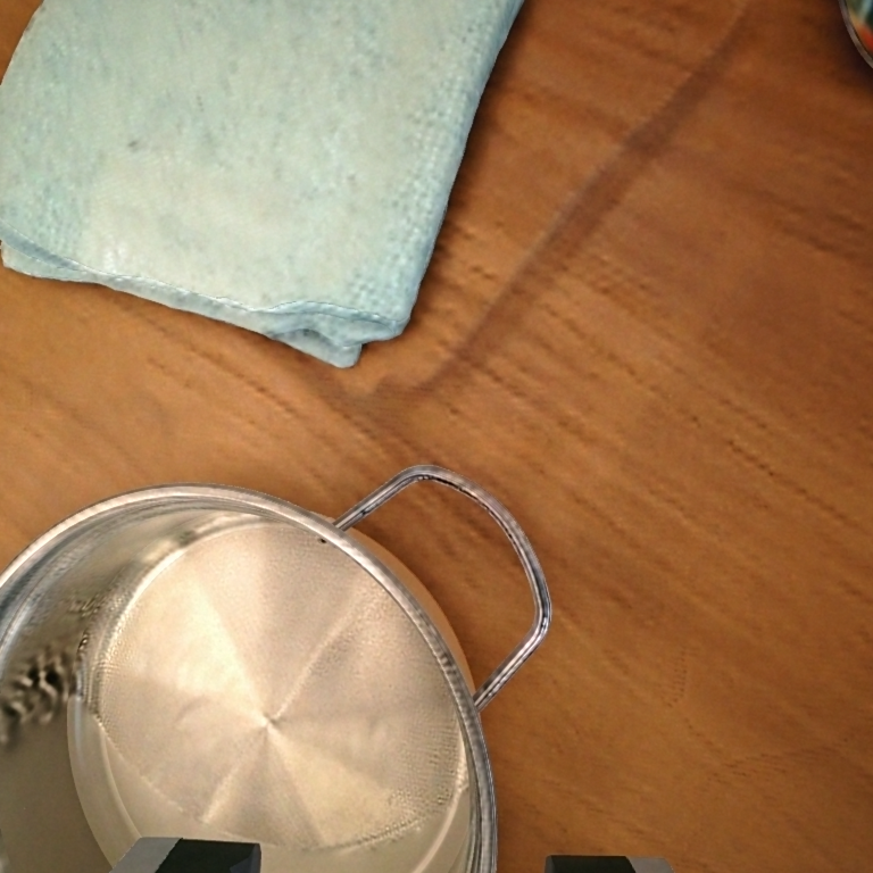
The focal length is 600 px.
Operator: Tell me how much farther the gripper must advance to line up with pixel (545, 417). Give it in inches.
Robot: 1.3 inches
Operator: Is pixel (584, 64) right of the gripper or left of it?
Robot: Right
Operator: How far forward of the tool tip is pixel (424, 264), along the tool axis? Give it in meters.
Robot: 0.033 meters
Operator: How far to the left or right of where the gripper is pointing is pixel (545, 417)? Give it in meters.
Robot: 0.026 meters right
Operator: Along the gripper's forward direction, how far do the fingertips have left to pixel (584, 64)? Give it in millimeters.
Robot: 29 millimeters
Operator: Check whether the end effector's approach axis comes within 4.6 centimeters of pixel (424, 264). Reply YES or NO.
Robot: NO
